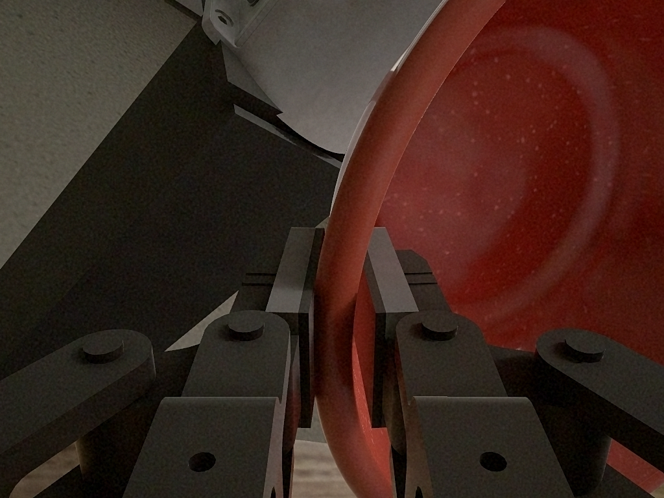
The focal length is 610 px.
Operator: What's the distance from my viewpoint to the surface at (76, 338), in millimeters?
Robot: 616 mm.
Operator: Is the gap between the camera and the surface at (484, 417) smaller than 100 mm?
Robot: Yes.
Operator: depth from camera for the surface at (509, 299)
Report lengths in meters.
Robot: 0.200 m.
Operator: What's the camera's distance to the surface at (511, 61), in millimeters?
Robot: 164 mm.
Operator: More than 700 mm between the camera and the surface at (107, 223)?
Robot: No.
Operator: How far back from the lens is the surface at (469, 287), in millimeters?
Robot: 191 mm.
